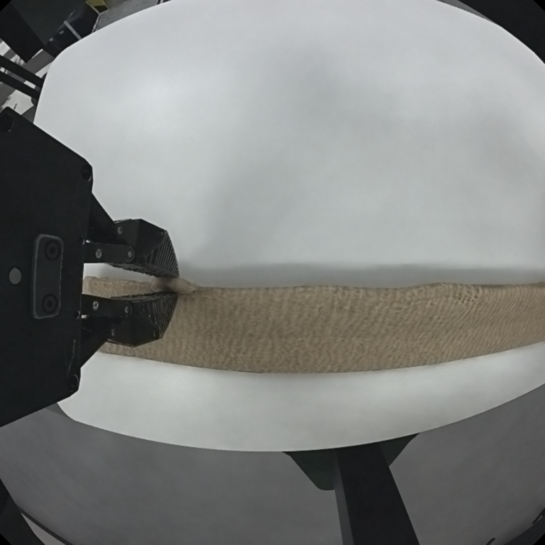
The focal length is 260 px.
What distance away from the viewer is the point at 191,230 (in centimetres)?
23.0

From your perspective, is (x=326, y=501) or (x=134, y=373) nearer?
(x=134, y=373)

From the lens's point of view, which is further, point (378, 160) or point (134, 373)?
point (134, 373)

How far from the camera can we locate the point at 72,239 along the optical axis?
6.3 cm

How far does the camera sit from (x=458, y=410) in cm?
23.2

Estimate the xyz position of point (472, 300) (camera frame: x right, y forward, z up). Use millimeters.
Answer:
(178, 184, -25)

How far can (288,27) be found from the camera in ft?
0.659

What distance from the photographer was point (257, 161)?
0.220 metres

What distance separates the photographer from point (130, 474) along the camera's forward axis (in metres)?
1.212

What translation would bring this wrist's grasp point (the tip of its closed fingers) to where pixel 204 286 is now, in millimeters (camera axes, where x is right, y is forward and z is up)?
(18, 36, -2)

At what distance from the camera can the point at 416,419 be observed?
0.774 ft

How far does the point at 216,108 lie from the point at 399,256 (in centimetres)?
22.6

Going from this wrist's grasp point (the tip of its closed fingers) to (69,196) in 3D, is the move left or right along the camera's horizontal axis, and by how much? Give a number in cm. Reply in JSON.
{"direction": "right", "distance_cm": 1.9}

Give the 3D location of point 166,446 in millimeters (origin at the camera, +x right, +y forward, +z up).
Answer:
(-597, 1152, -981)

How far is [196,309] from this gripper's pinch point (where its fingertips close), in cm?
2.9

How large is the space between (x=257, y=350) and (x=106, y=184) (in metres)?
0.233

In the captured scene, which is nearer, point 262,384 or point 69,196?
point 69,196

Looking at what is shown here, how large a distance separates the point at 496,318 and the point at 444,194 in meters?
0.138

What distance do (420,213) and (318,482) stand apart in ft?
3.375

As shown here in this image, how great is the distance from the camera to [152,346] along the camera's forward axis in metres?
0.231

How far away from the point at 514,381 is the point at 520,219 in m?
0.217

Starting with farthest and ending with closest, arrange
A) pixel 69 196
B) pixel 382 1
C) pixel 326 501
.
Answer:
1. pixel 326 501
2. pixel 382 1
3. pixel 69 196

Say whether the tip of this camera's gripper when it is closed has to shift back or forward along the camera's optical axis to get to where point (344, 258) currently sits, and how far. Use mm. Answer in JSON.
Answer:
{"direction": "forward", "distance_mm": 26}

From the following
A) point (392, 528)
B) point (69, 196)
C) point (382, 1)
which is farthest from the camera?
point (392, 528)

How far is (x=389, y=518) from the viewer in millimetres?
378

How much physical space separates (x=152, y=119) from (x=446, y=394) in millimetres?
445

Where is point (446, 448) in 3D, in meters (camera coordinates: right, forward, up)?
(1.032, 1.045, -1.045)
